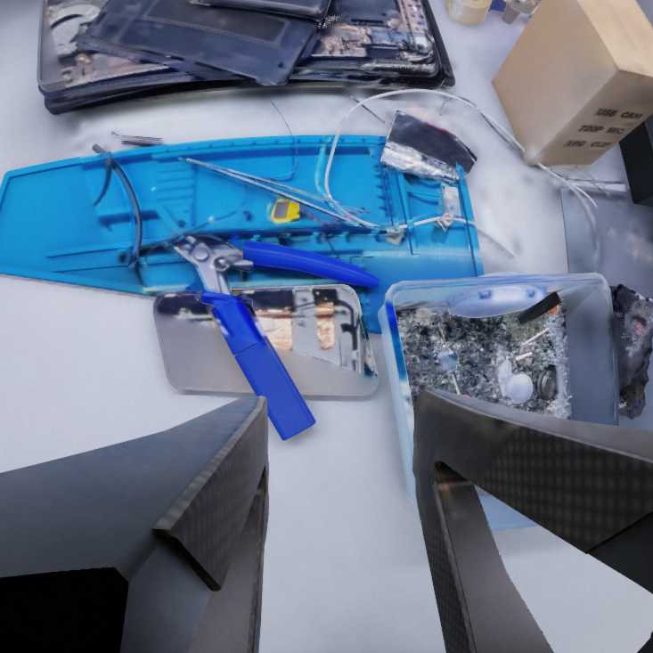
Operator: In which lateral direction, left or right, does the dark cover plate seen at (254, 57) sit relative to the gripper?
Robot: left
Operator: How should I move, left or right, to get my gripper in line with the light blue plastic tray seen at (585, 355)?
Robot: right
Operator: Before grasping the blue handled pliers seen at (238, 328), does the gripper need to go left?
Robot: yep
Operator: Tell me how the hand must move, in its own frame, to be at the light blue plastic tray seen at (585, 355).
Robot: 19.7 cm to the right, 5.8 cm down, 16.4 cm forward
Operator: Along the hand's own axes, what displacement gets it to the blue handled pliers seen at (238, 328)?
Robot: 3.9 cm to the left, 4.5 cm down, 17.9 cm forward
